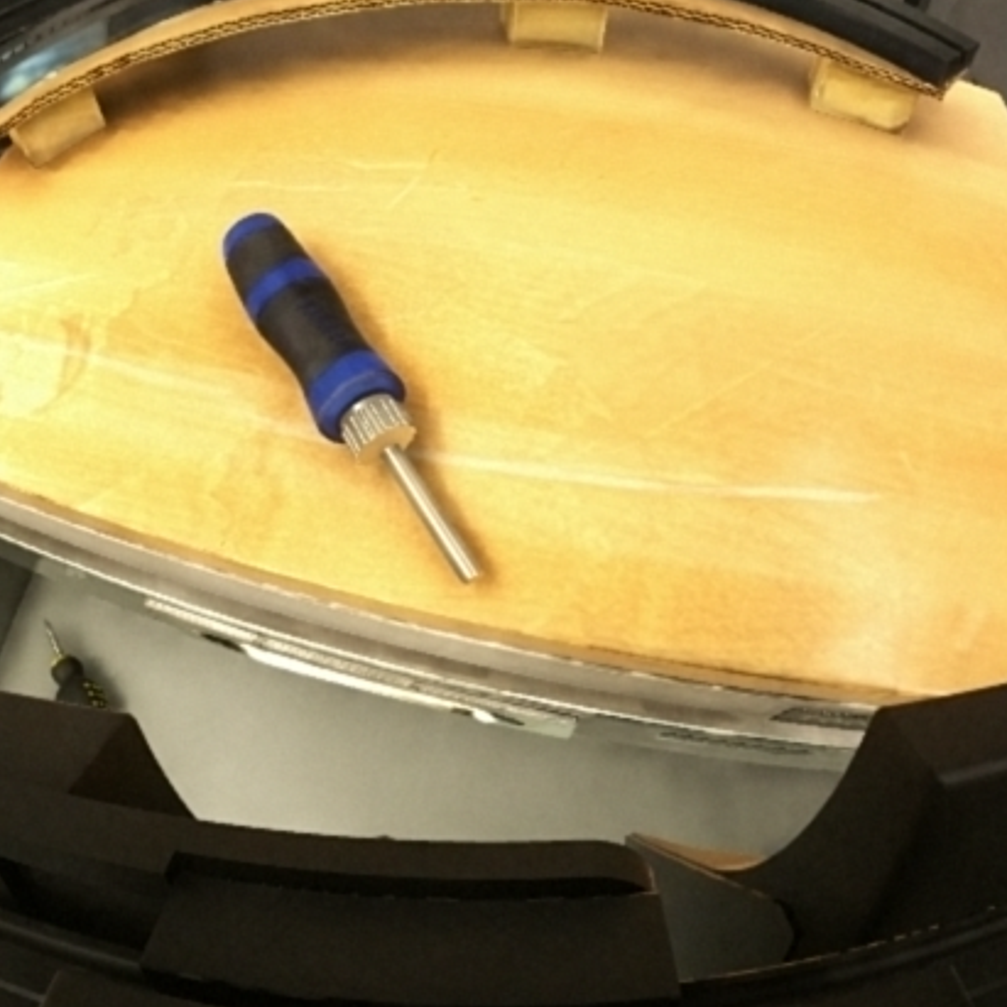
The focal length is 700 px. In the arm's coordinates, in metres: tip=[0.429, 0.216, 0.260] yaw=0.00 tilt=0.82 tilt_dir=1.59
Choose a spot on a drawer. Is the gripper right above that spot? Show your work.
Drawer: at (314, 660)
Going straight down, the gripper lands at: (518, 834)
Gap right in the image ≈ -0.083 m
Gap up in the image ≈ 0.072 m
Image right, in the arm's axes = (cos(yaw), sin(yaw)) = (cos(0.00), sin(0.00)) = (1.000, 0.000)
Image up, in the arm's axes = (-sin(yaw), cos(yaw)) = (0.000, 1.000)
Move = gap right · image right + gap up · image up = -0.083 · (1.000, 0.000) + 0.072 · (0.000, 1.000) = (-0.083, 0.072) m
Goal = tip + move = (0.429, 0.216) + (-0.083, 0.072) = (0.346, 0.288) m
Length of the move = √((-0.083)² + 0.072²) = 0.110 m
Lined up (within 0.02 m)? 0.110 ≥ 0.02, so no
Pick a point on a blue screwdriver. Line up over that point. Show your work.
Blue screwdriver: at (373, 398)
Going straight down, the gripper lands at: (518, 834)
Gap right in the image ≈ -0.044 m
Gap up in the image ≈ 0.136 m
Image right, in the arm's axes = (cos(yaw), sin(yaw)) = (cos(0.00), sin(0.00)) = (1.000, 0.000)
Image up, in the arm's axes = (-sin(yaw), cos(yaw)) = (0.000, 1.000)
Move = gap right · image right + gap up · image up = -0.044 · (1.000, 0.000) + 0.136 · (0.000, 1.000) = (-0.044, 0.136) m
Goal = tip + move = (0.429, 0.216) + (-0.044, 0.136) = (0.385, 0.352) m
Length of the move = √((-0.044)² + 0.136²) = 0.143 m
Lined up to begin with (within 0.02 m)? 0.143 ≥ 0.02, so no
